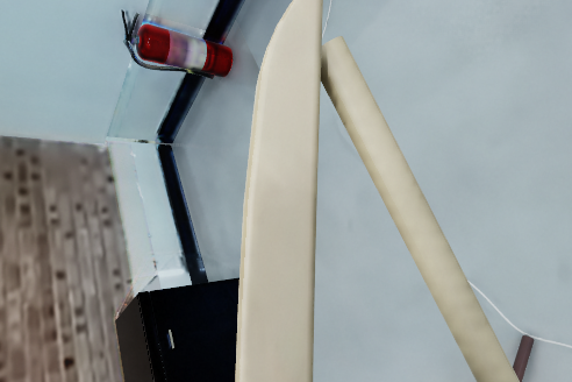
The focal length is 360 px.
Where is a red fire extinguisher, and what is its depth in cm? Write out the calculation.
Location: (176, 48)
Edge pixels: (124, 34), (228, 72)
Apparent span = sqrt((228 - 124)**2 + (72 - 34)**2) = 111 px
Physical span ~ 46.3 cm
Depth = focal length * physical span / apparent span = 360 * 46.3 / 111 = 150.2 cm
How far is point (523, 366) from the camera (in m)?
0.72
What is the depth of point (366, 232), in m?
1.07
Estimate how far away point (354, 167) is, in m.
1.10
